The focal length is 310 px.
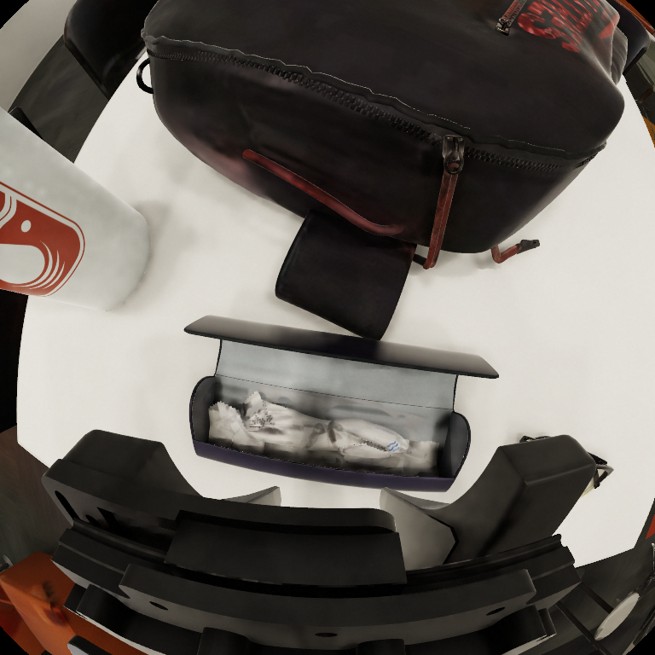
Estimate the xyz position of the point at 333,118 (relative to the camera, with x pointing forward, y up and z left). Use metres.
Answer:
(0.100, 0.082, -0.002)

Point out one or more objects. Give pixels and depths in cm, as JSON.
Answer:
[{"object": "spectacle case", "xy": [402, 372], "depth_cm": 19.5}]

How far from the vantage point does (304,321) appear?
20.2 cm

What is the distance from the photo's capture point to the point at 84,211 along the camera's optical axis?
0.128m

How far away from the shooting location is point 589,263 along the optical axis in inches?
7.89

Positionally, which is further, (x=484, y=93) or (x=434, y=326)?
(x=434, y=326)

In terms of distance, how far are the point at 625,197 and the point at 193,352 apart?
1.528ft

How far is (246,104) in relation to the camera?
103 millimetres

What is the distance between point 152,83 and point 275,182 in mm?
106

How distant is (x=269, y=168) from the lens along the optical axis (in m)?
0.129

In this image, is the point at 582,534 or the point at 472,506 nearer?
the point at 472,506

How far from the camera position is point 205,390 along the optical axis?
179 millimetres

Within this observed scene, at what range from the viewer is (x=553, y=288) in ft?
0.655

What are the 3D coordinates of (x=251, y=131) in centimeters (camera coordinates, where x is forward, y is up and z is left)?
(12.0, 9.2, 3.6)

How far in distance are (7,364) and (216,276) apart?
0.435 meters

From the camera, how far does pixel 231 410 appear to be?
181mm

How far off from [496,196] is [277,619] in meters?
0.154

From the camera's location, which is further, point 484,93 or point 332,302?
point 332,302
